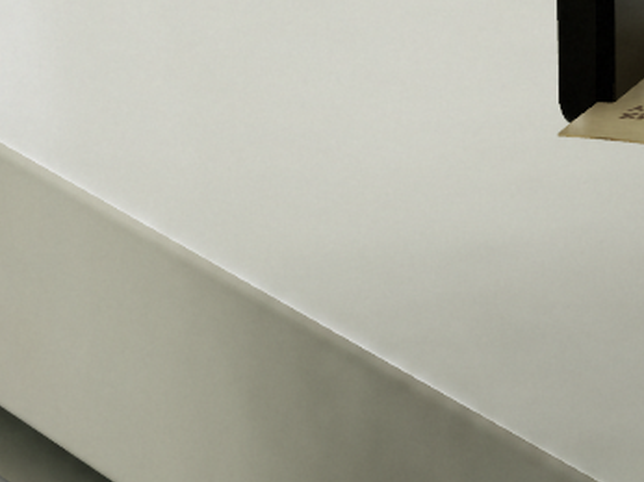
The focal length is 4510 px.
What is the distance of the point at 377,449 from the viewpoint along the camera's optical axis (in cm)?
51.3

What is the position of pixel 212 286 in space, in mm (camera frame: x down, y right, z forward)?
(5, -13, 541)

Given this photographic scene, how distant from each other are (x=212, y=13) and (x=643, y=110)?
18.3cm

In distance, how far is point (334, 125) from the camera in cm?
58.5

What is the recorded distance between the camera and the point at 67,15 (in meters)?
0.637

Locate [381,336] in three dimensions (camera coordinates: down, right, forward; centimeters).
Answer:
(1.1, 0.7, 51.4)

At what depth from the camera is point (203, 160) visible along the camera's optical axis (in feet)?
1.889

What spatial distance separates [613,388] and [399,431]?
27mm

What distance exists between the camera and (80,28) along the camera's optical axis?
63.1cm

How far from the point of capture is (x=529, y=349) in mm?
507

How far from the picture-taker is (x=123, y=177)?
22.51 inches

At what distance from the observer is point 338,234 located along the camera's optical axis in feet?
1.794

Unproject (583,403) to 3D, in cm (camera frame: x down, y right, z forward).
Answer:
(1.8, 2.9, 49.2)

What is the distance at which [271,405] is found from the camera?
53.5cm
